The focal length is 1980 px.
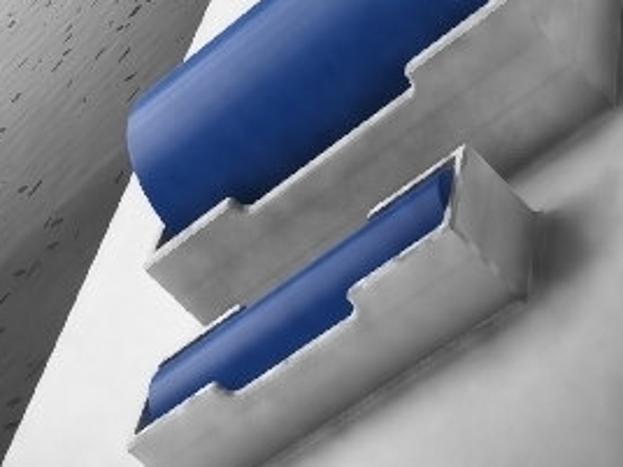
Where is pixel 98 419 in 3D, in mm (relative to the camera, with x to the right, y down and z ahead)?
(-33, 29, 304)

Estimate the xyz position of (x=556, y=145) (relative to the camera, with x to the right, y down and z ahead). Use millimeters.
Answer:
(31, -11, 248)

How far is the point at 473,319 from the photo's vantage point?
0.226m

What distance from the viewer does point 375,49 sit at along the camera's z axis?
251mm

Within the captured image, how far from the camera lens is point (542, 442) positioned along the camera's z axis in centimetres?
19.7

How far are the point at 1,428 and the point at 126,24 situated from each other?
0.207m

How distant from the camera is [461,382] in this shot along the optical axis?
22.0 centimetres

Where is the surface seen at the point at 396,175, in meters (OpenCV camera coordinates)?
(0.011, -0.007, 0.255)

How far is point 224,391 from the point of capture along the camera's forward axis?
0.238 meters

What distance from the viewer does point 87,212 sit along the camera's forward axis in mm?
432

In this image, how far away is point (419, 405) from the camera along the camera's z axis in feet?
0.734

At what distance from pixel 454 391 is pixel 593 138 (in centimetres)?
4.1

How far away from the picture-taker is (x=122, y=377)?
12.22 inches

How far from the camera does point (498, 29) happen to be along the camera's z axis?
0.790 ft
